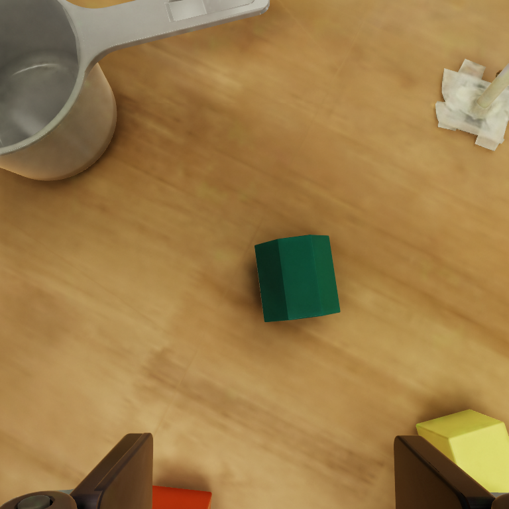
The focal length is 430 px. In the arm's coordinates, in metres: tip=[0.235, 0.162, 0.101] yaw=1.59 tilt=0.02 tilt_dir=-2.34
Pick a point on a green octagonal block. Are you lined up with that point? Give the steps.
Green octagonal block: at (301, 267)
Spot straight below the gripper: (266, 385)
Offset right in the image ≈ 0.015 m
Offset up in the image ≈ 0.060 m
Image right, in the arm's axes = (cos(yaw), sin(yaw)) = (cos(1.59), sin(1.59)) = (-0.019, 1.000)
Image up, in the arm's axes = (-sin(yaw), cos(yaw)) = (-1.000, -0.019)
Move = offset right · image right + offset up · image up = 0.015 · (-0.019, 1.000) + 0.060 · (-1.000, -0.019) = (-0.060, 0.014) m
Goal = tip + move = (0.235, 0.162) + (-0.060, 0.014) = (0.175, 0.176) m
Length of the move = √((-0.060)² + 0.014²) = 0.062 m
Lined up (within 0.02 m)? 0.062 ≥ 0.02, so no
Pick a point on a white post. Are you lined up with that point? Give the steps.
White post: at (477, 105)
Spot straight below the gripper: (266, 385)
Offset right in the image ≈ 0.116 m
Offset up in the image ≈ 0.153 m
Image right, in the arm's axes = (cos(yaw), sin(yaw)) = (cos(1.59), sin(1.59)) = (-0.019, 1.000)
Image up, in the arm's axes = (-sin(yaw), cos(yaw)) = (-1.000, -0.019)
Move = offset right · image right + offset up · image up = 0.116 · (-0.019, 1.000) + 0.153 · (-1.000, -0.019) = (-0.155, 0.113) m
Goal = tip + move = (0.235, 0.162) + (-0.155, 0.113) = (0.080, 0.275) m
Length of the move = √((-0.155)² + 0.113²) = 0.192 m
Lined up (within 0.02 m)? 0.192 ≥ 0.02, so no
